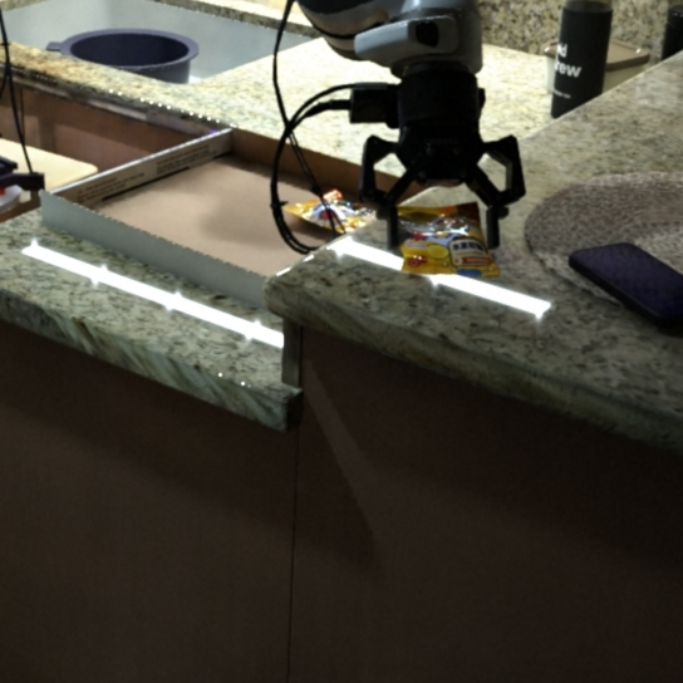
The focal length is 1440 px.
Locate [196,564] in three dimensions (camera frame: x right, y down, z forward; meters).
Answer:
(-0.152, 0.233, 1.516)

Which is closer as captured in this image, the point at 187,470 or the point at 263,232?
the point at 187,470

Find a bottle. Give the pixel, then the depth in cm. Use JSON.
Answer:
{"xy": [585, 40], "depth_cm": 199.3}

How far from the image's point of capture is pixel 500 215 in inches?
52.59

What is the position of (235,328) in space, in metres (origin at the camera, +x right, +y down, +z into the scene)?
(-0.106, -0.013, 1.442)

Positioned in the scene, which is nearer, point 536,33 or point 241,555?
point 241,555

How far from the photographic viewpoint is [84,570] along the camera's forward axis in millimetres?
1631

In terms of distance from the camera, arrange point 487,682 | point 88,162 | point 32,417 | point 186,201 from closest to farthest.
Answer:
1. point 487,682
2. point 32,417
3. point 186,201
4. point 88,162

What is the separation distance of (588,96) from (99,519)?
0.931m

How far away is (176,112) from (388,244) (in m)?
0.787

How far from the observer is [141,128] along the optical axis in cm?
211.9

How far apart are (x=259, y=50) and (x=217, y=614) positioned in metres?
1.289

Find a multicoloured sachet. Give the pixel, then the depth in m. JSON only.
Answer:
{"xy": [421, 229], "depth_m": 1.344}

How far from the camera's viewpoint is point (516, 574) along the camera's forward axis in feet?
4.179

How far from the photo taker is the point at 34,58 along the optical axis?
221.8 cm

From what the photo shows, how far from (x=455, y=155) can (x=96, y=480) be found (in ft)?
1.779

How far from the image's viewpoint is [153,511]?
1.524m

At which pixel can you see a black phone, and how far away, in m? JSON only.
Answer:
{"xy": [677, 294], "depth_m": 1.246}

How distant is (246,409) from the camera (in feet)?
4.437

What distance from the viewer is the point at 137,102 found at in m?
2.064
